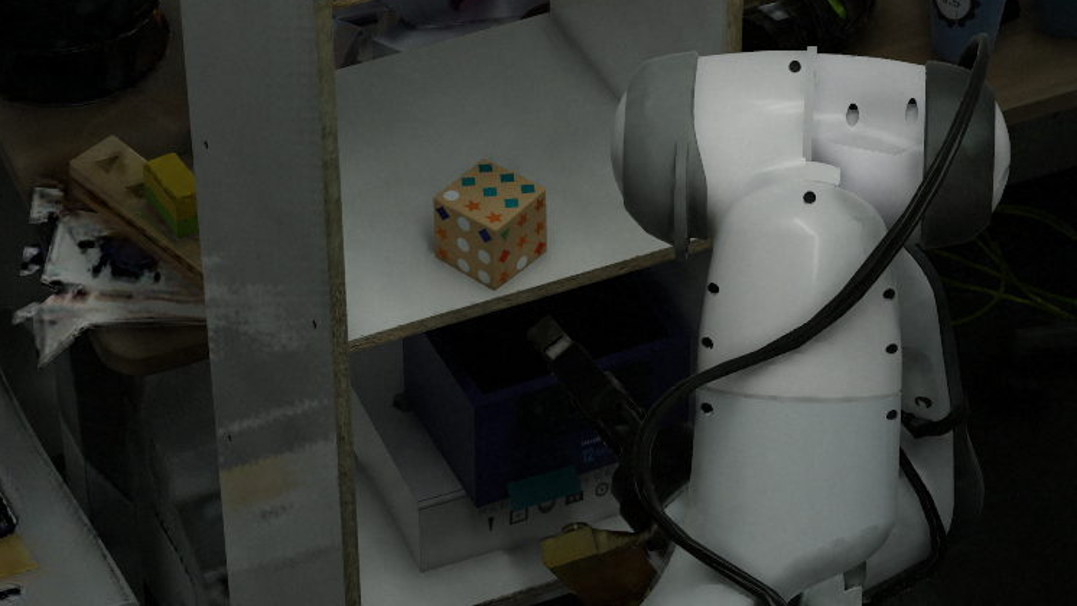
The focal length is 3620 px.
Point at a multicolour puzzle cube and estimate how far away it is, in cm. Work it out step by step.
Location: (511, 237)
Opposite edges: (463, 272), (517, 174)
Span in pixels = √((517 − 463)² + (272 − 174)²) = 112 px
Real span ≈ 7.9 cm
Depth = focal length × real span / span in pixels = 3620 × 7.9 / 112 = 255.3 cm
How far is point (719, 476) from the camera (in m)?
1.92
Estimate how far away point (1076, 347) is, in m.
3.94
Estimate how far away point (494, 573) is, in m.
2.75
